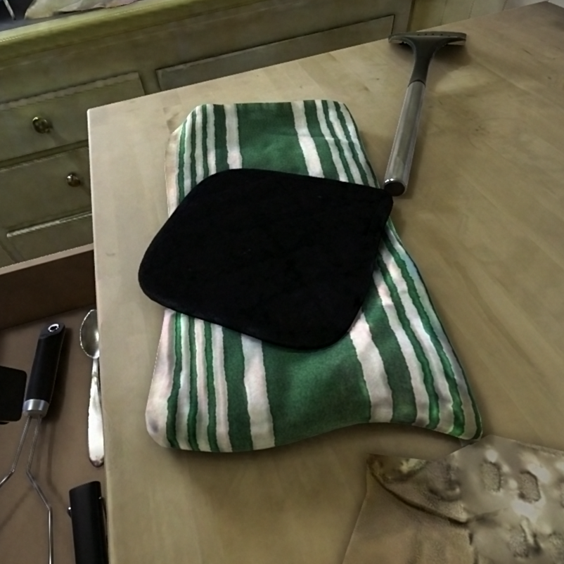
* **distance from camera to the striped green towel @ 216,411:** 20.8 cm.
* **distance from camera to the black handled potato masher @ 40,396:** 40.4 cm.
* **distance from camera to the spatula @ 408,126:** 37.8 cm.
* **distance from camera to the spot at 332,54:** 53.7 cm.
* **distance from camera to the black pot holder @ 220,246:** 27.4 cm.
